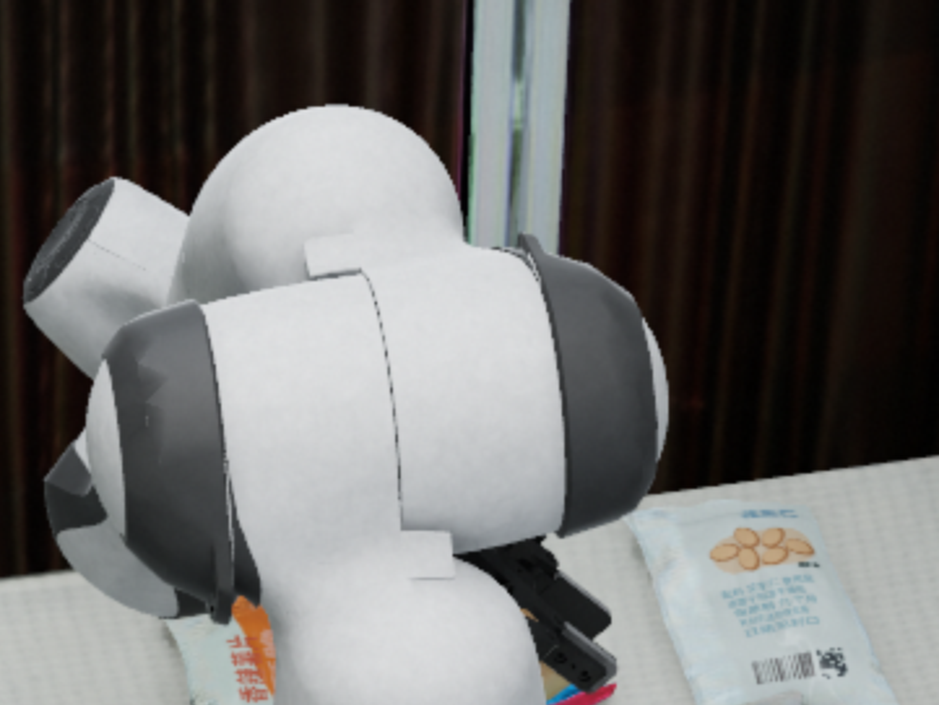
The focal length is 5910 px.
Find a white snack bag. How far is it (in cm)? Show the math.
Pixel: (781, 604)
Opposite edges: (678, 655), (845, 591)
Apparent size = sqrt((845 - 678)**2 + (655 - 591)**2) = 179 px
Physical size ~ 10.1 cm
Distance = focal length * physical size / apparent size = 5910 * 10.1 / 179 = 333.5 cm
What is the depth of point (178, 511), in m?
2.195
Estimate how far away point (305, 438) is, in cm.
218.7
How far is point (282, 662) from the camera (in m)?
2.224
